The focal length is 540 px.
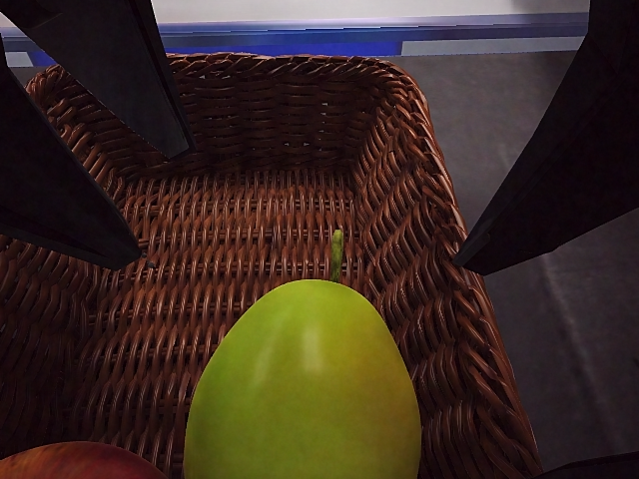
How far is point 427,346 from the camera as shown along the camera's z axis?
0.632 ft

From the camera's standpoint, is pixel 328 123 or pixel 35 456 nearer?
pixel 35 456

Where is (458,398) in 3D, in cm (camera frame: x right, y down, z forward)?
(4.5, 5.1, 17.2)

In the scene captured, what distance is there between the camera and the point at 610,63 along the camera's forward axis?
103 millimetres

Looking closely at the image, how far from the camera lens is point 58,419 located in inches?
8.07

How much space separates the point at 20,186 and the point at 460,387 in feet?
0.45

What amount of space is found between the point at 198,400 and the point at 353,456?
4.8 centimetres

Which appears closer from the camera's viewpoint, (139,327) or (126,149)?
(139,327)

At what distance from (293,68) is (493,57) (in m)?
0.19

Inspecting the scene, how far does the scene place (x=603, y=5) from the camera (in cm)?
10.3

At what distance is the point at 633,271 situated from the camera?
269 millimetres

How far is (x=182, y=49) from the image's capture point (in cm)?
57.6

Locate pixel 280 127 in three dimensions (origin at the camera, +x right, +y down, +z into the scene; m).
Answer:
(-0.021, -0.059, 0.283)

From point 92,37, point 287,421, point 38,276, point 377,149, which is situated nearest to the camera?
point 287,421

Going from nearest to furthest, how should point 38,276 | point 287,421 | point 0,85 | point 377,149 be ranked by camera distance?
point 0,85, point 287,421, point 38,276, point 377,149

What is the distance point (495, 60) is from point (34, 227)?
352mm

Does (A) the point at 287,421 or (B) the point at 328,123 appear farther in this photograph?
(B) the point at 328,123

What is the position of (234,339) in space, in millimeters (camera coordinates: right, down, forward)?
(-25, 29, 156)

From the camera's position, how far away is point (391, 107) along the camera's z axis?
0.27 m

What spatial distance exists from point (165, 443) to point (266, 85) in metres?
0.17

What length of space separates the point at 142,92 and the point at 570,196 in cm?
12.9

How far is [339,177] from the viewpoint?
11.51 inches

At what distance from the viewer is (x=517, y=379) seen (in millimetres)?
232
